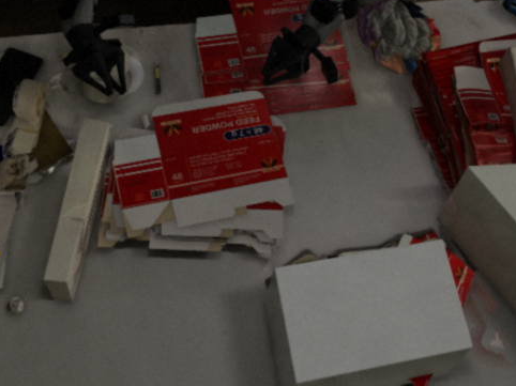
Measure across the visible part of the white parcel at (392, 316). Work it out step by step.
Actual size ≈ 34.9 cm
Endpoints: (269, 338), (461, 305)
Size in the image = √((461 - 269)² + (338 - 305)²) = 195 px
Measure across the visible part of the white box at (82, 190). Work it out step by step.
Actual size ≈ 34.3 cm
Endpoints: (55, 300), (101, 119)
Size in the image = √((101 - 55)² + (300 - 119)²) = 187 px
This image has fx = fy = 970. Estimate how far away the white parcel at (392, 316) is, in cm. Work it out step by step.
Depth = focal length · actual size / size in the image = 970 · 34.9 / 195 = 173.6 cm
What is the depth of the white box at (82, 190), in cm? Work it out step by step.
Depth = focal length · actual size / size in the image = 970 · 34.3 / 187 = 177.9 cm
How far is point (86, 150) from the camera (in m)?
1.833
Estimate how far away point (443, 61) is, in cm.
205.6
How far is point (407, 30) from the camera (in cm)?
223.8
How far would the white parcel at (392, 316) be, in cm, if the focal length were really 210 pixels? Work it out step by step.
Depth = focal length · actual size / size in the image = 210 · 34.9 / 195 = 37.6 cm
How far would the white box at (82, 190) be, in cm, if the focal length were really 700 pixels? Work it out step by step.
Depth = focal length · actual size / size in the image = 700 · 34.3 / 187 = 128.4 cm
